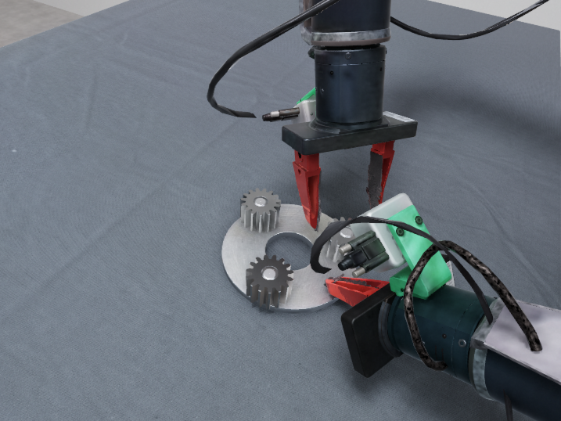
Q1. Length of the straight line joining the spot at pixel 423,275 and the silver gear at 251,215? (in centimeters)
A1. 19.4 cm

Q2. Taking the silver gear at 251,215 as the reference, how far behind it is the spot at pixel 499,84 in depth? (in centimeters)
A2. 34.0 cm

Q3. I'd like the distance from the camera to the spot at pixel 549,401. (in centimeters)
A3. 19.9 cm

